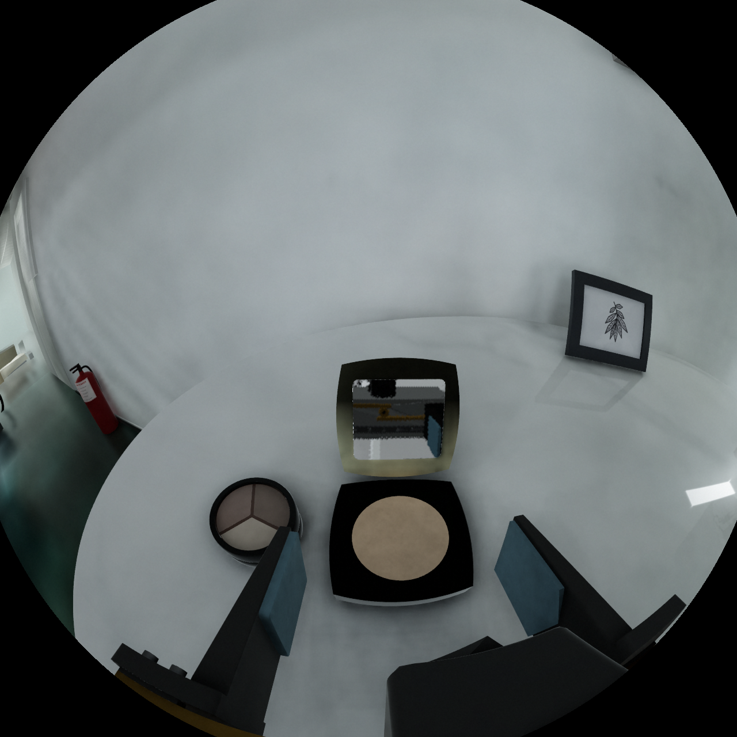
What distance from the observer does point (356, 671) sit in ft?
0.221

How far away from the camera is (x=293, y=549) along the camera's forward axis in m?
0.075

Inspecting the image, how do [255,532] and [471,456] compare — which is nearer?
[255,532]

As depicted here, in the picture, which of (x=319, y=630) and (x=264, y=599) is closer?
(x=264, y=599)

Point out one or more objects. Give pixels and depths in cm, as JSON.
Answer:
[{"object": "red fire extinguisher", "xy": [102, 413], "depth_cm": 100.7}, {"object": "black square powder compact", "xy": [413, 553], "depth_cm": 10.8}]

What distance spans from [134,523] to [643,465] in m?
0.398

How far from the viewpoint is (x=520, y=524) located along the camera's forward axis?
0.079m

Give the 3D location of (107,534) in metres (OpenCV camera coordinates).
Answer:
(-0.177, 0.113, 0.100)

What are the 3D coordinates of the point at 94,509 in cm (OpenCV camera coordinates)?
(-20.6, 10.6, 11.1)

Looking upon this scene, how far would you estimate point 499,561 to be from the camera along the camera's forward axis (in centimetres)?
8.4

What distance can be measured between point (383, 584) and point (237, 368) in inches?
10.14

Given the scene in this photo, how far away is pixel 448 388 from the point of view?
0.139m

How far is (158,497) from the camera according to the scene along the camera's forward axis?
137 mm

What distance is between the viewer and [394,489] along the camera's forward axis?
0.463 feet

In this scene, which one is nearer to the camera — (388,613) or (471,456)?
(388,613)

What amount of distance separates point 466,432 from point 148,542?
0.239m

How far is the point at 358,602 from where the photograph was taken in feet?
0.305

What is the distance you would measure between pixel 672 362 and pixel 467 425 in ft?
1.696
